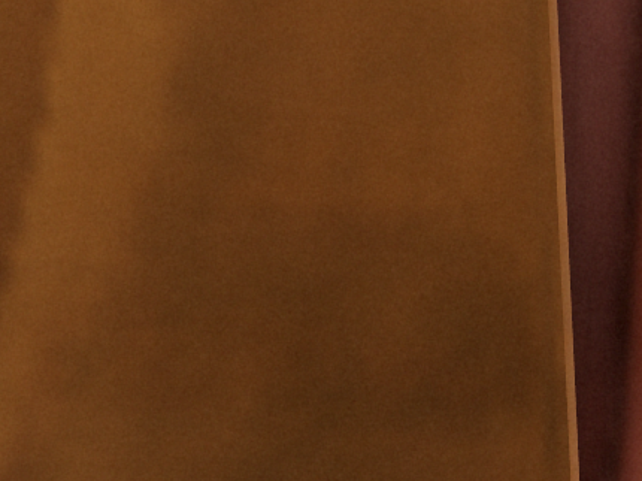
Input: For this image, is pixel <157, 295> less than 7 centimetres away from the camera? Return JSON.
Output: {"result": false}
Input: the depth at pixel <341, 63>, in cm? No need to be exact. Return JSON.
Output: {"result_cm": 10}
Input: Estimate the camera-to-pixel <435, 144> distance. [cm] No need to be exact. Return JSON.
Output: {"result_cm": 10}
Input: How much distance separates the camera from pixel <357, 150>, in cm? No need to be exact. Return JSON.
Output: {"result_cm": 10}
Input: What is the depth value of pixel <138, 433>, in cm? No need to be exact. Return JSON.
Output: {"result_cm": 10}
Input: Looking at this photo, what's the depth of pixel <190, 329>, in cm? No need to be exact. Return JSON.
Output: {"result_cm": 10}
